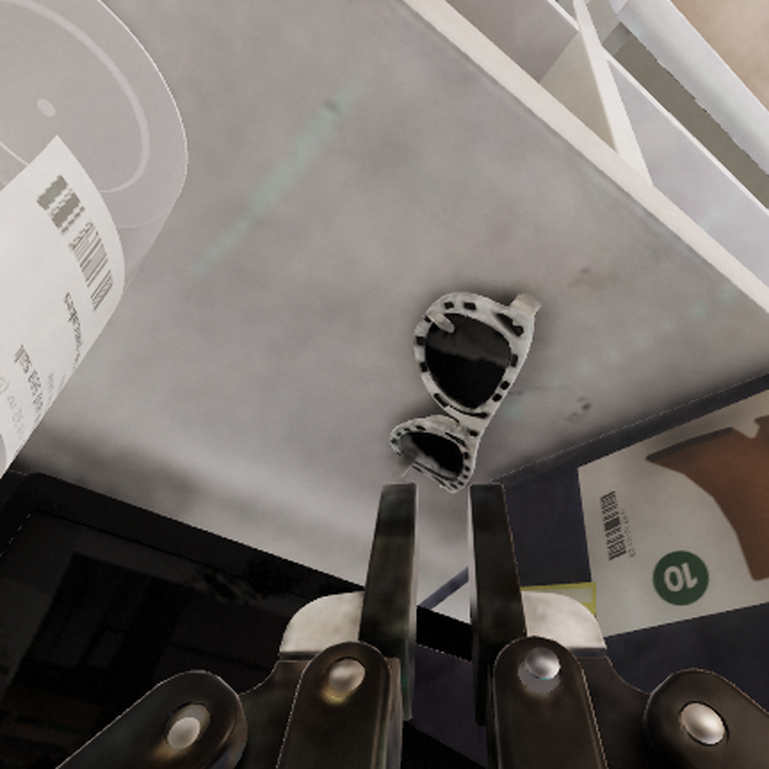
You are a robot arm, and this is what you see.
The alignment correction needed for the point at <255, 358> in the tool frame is 8 centimeters left and 2 centimeters down.
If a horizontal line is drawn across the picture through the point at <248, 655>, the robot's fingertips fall above it.
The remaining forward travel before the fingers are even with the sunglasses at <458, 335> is 9 centimeters.
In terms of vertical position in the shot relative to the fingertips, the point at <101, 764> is further down.
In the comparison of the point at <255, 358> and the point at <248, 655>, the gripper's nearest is the point at <255, 358>.
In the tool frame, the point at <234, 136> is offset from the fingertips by 6 centimeters left, 7 centimeters up and 9 centimeters forward.
